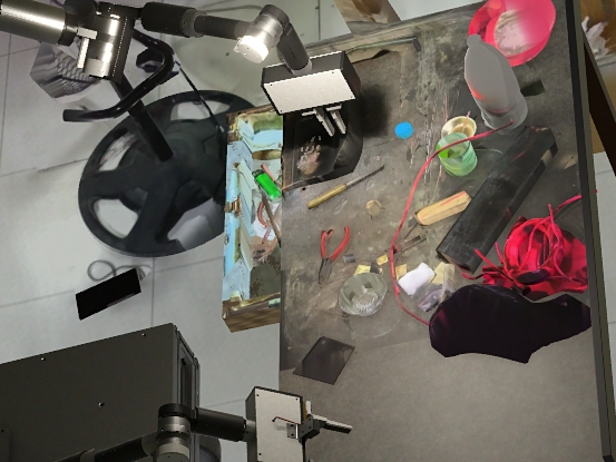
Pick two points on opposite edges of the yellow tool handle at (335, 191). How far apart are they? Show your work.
True span ≈ 15.7 cm
Opposite edges: (307, 207), (384, 164)
Span in pixels = √((384 − 307)² + (207 − 164)²) = 88 px
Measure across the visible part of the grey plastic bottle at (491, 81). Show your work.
True span ≈ 8.0 cm
Opposite edges: (471, 91), (513, 72)
Span in pixels = √((513 − 471)² + (91 − 72)²) = 46 px
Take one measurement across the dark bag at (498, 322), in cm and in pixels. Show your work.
True span ≈ 27.0 cm
Opposite edges: (431, 317), (586, 330)
Span in pixels = √((586 − 431)² + (330 − 317)²) = 156 px
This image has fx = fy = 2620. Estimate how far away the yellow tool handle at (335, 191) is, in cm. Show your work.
Depth = focal length × true span / span in pixels = 2620 × 15.7 / 88 = 467.4 cm
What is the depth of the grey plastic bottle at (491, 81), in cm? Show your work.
Depth = focal length × true span / span in pixels = 2620 × 8.0 / 46 = 455.7 cm
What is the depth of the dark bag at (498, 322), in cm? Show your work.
Depth = focal length × true span / span in pixels = 2620 × 27.0 / 156 = 453.5 cm
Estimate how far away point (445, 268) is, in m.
4.451
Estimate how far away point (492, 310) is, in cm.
433.8
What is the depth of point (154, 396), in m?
4.883
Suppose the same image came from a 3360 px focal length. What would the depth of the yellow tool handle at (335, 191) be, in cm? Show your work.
Depth = focal length × true span / span in pixels = 3360 × 15.7 / 88 = 599.5 cm
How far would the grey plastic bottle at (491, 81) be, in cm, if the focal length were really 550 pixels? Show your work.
Depth = focal length × true span / span in pixels = 550 × 8.0 / 46 = 95.7 cm
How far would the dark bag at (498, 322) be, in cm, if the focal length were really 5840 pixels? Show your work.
Depth = focal length × true span / span in pixels = 5840 × 27.0 / 156 = 1010.8 cm
